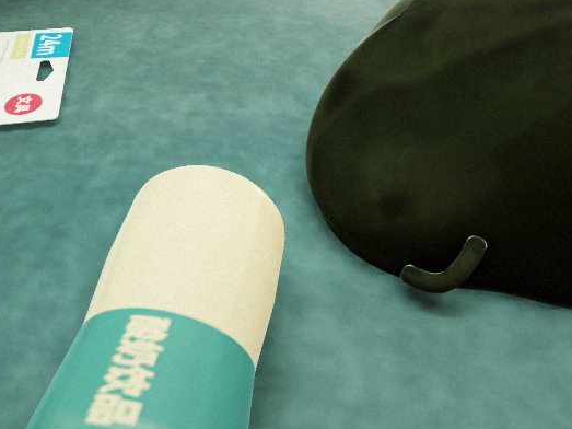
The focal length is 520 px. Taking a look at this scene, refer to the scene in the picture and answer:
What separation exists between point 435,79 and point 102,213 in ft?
0.589

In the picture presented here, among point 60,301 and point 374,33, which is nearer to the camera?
point 60,301

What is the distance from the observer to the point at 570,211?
0.690 feet

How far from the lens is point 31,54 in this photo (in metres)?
0.382

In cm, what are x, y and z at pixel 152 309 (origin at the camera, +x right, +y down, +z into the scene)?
(-4.0, 2.9, 15.9)

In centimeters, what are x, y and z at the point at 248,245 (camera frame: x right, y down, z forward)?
(-1.3, 1.1, 18.7)

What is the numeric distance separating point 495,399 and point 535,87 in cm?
12.5

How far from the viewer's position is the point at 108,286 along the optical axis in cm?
17.2

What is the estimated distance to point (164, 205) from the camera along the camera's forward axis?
190mm

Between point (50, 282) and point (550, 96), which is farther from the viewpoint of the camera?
point (50, 282)

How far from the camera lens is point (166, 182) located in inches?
7.88

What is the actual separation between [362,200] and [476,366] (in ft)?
0.285

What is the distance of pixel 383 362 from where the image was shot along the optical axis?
220 mm

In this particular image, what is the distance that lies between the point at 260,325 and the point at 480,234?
0.107 meters

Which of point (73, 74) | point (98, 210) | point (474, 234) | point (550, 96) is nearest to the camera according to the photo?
point (550, 96)

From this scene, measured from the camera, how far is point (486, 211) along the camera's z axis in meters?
0.221

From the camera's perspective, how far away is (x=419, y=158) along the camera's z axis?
231 millimetres

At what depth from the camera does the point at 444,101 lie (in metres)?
0.230

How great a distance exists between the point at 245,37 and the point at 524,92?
0.868ft

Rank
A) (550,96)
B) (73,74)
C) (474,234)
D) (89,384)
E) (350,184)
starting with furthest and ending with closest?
(73,74) > (350,184) > (474,234) > (550,96) > (89,384)

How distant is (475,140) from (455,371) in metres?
0.097

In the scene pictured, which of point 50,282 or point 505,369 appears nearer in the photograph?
point 505,369

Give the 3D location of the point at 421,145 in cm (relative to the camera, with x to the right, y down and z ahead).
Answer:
(6.0, -3.1, 23.2)
